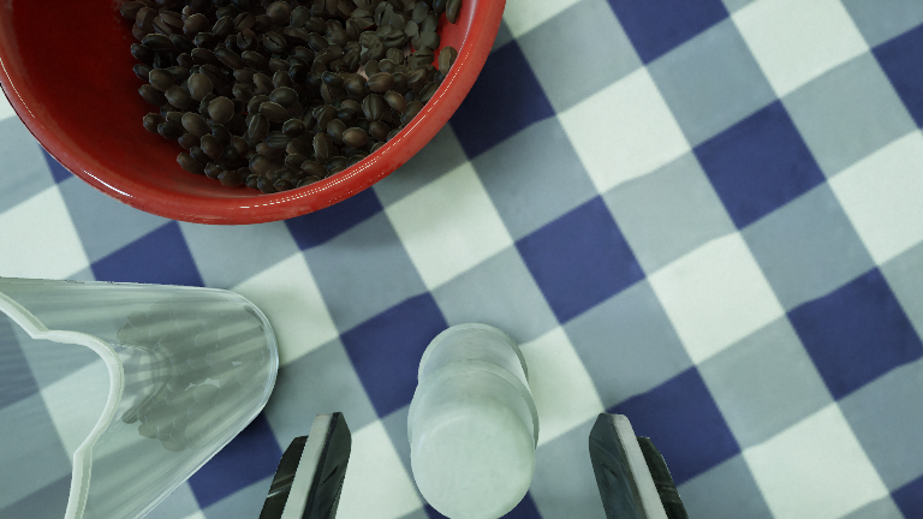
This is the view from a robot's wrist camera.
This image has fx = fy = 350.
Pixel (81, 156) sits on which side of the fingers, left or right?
left

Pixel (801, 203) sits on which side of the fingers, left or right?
right

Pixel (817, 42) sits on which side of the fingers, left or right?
right

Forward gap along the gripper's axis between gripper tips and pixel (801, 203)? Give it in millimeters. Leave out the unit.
69

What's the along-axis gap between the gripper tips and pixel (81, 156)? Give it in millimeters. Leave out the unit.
36

